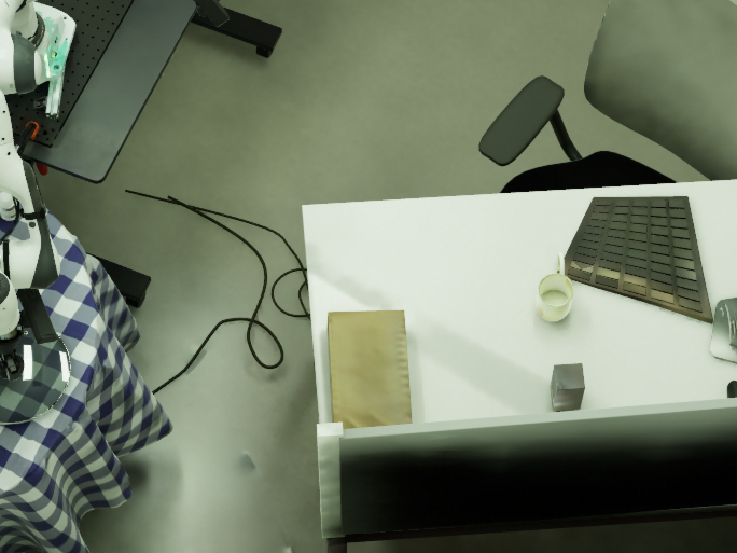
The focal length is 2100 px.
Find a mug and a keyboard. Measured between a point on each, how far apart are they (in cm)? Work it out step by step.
Mug: pixel (555, 295), depth ≈ 459.3 cm
Keyboard: pixel (640, 250), depth ≈ 464.5 cm
Gap across the image ≈ 21.5 cm
Depth gap = 464.5 - 459.3 = 5.2 cm
Total distance = sqrt(gap across the image^2 + depth gap^2) = sqrt(21.5^2 + 5.2^2) = 22.1 cm
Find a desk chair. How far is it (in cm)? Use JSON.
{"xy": [704, 61], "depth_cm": 468.2}
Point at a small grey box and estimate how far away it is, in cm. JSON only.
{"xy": [561, 382], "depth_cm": 438.9}
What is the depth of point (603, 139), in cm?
563.8
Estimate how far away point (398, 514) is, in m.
4.251
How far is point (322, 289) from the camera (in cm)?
458.6
